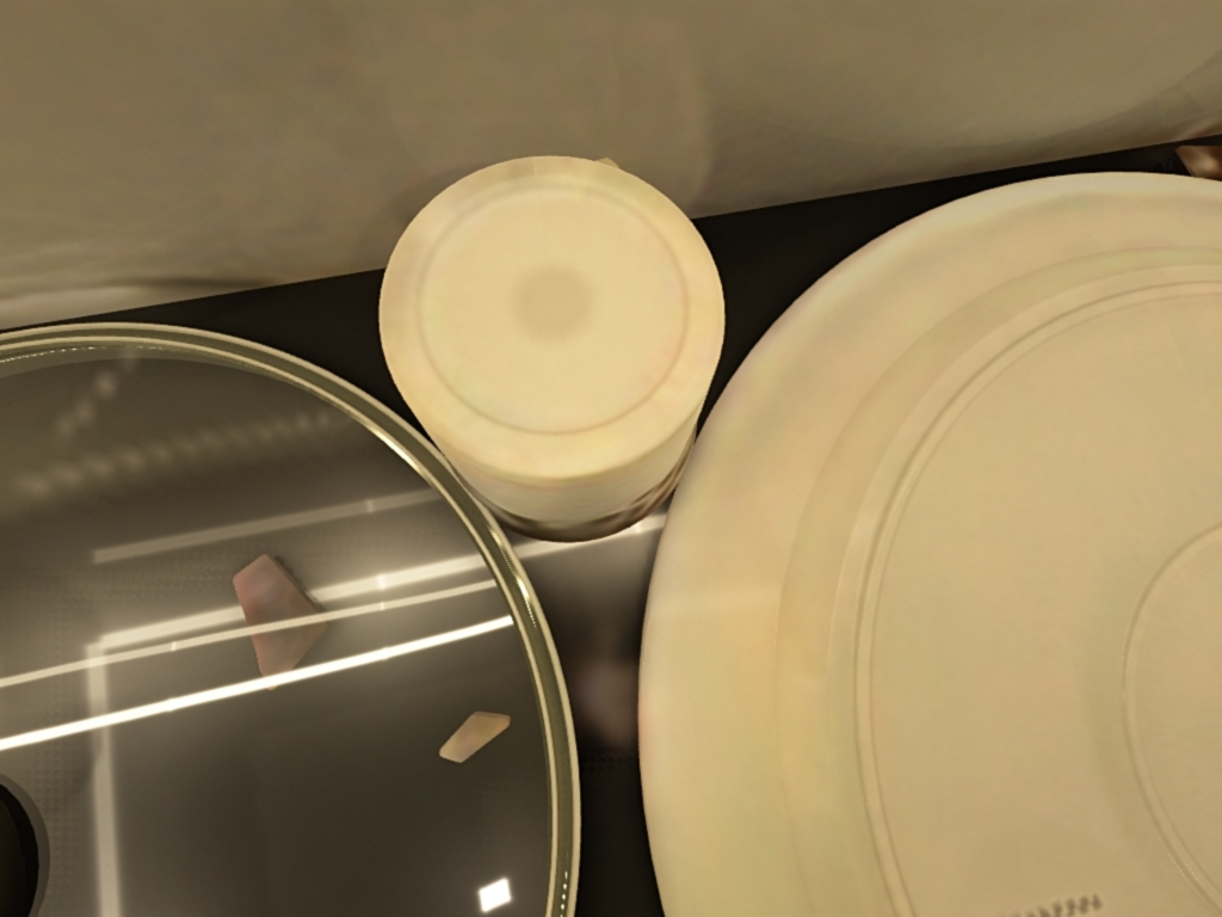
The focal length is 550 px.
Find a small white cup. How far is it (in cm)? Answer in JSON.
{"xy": [569, 287], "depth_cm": 8.9}
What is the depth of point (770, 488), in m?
0.14
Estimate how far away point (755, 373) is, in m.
0.15
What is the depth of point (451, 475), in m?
0.14
